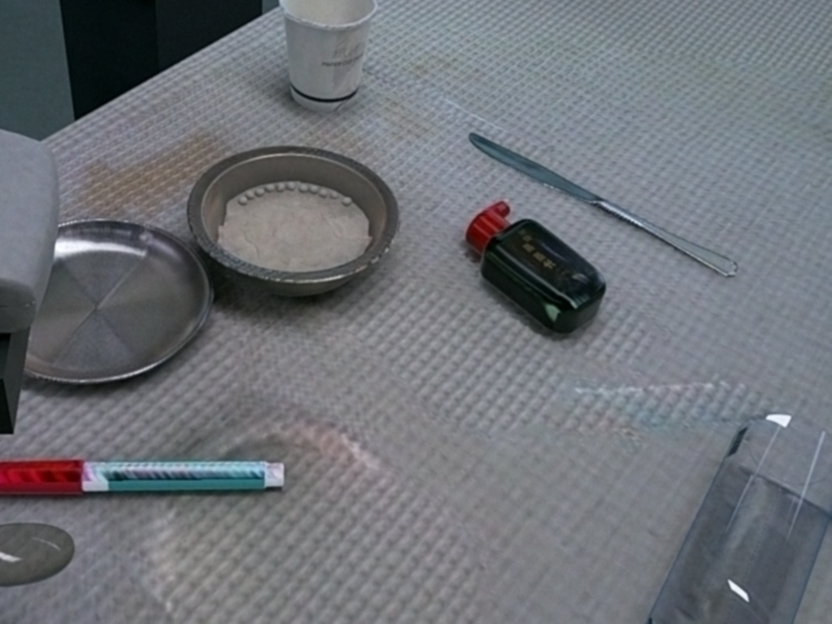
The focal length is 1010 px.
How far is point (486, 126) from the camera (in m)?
0.800
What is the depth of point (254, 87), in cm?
80.6
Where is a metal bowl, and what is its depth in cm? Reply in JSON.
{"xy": [213, 203], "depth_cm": 66.5}
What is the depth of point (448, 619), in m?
0.498
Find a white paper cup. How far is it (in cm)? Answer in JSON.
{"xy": [322, 56], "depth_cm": 75.1}
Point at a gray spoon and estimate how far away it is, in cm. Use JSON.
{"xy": [9, 554], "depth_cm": 42.4}
